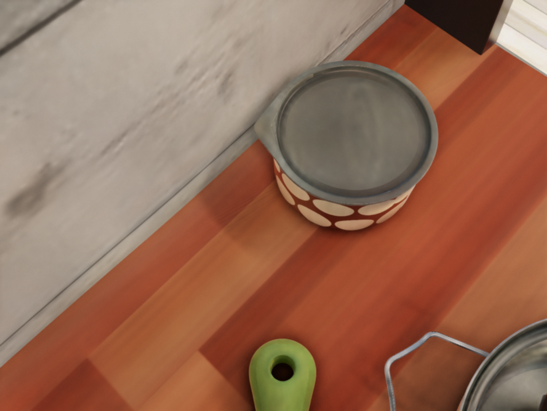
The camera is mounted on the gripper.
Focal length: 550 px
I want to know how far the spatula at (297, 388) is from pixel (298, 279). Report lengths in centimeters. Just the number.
4.6
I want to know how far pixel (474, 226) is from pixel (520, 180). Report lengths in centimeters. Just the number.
3.1
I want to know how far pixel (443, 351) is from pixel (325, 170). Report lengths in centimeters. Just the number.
8.1
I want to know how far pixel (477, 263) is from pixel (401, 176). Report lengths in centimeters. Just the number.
5.1
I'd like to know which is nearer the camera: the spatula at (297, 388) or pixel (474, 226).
spatula at (297, 388)
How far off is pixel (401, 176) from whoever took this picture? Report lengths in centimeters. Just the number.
20.2
